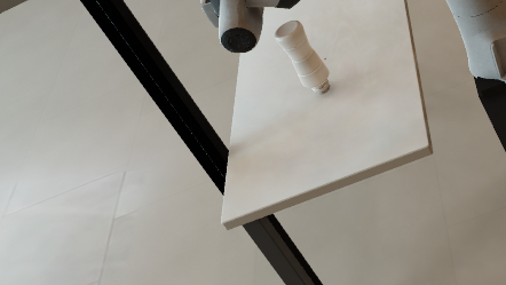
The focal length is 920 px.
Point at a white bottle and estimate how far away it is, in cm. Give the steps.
Pixel: (301, 55)
Endpoints: (283, 24), (325, 92)
Size in pixels = √((325 - 283)² + (92 - 24)²) = 80 px
Physical size ≈ 18.3 cm
Depth = focal length · physical size / size in pixels = 920 · 18.3 / 80 = 210.4 cm
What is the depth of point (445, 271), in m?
2.44
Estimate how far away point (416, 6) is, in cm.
351.5
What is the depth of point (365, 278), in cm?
255.4
